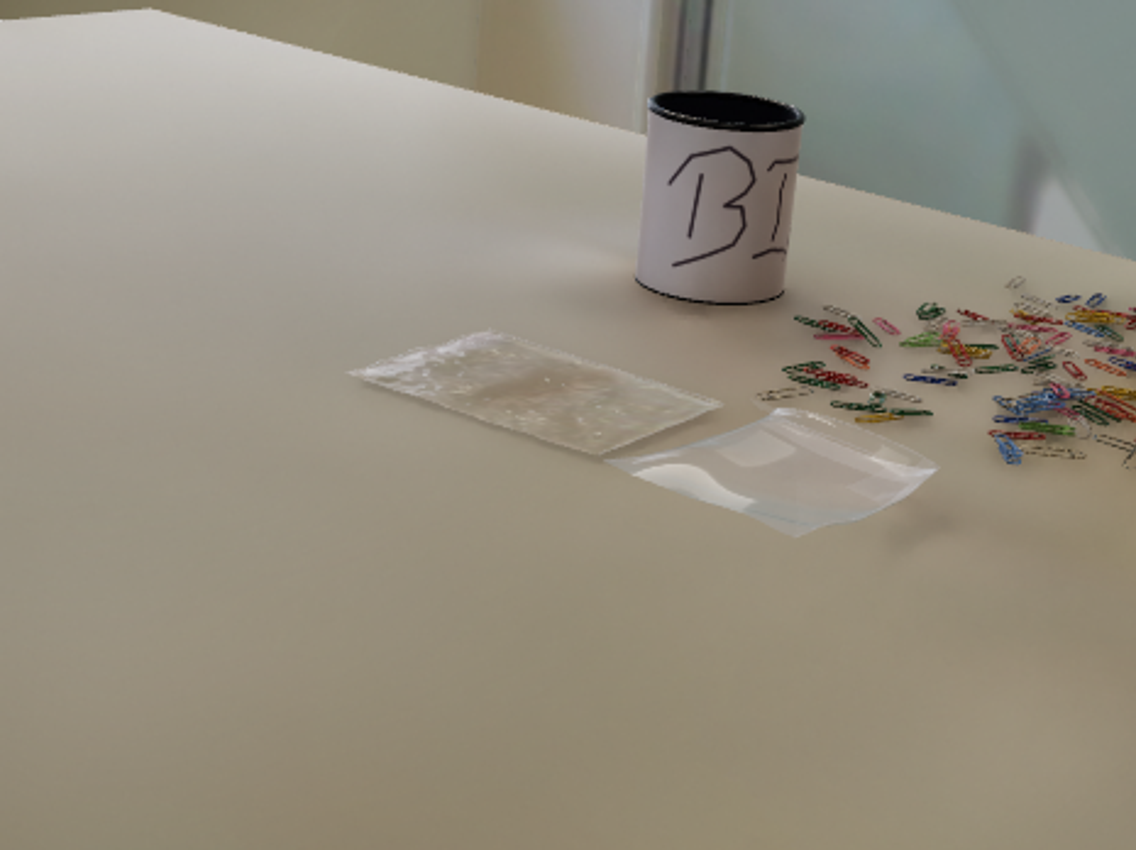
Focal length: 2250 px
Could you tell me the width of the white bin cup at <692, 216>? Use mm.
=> roughly 81 mm
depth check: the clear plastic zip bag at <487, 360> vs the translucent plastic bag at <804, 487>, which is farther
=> The clear plastic zip bag is further away.
